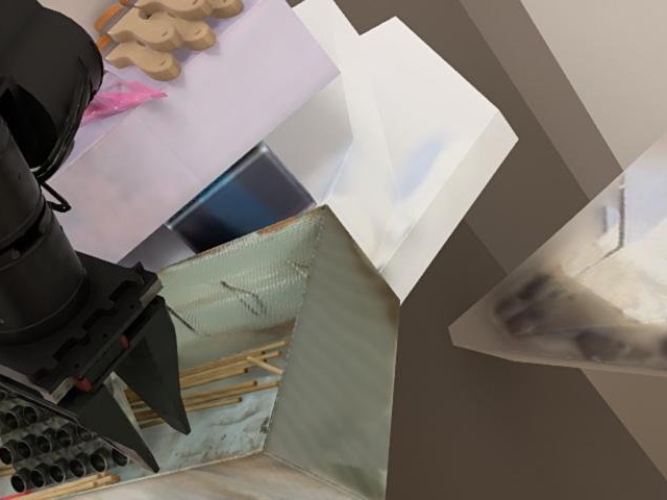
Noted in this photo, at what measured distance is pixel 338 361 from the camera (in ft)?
1.538

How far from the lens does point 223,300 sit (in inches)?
22.65

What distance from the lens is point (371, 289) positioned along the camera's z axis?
517mm

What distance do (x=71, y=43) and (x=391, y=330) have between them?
0.749ft

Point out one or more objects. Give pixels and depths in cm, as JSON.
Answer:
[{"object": "tan skewer", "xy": [222, 390], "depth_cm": 59.2}]

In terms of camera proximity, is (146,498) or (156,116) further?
(156,116)

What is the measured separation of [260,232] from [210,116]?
0.261 feet

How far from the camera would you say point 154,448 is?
60.9 cm

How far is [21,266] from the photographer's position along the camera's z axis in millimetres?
415

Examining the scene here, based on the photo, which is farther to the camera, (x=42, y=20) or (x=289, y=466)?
(x=42, y=20)

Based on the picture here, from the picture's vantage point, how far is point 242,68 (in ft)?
1.771

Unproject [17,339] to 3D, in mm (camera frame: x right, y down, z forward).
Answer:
(-149, 42, 439)

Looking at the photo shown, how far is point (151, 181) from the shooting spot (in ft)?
1.820

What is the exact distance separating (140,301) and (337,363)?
102 mm

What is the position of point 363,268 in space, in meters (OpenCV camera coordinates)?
(0.016, 0.010, 0.515)

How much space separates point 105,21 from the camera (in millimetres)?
626

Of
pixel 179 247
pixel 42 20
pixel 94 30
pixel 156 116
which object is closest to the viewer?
pixel 42 20

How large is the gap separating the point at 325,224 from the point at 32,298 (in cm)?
15.3
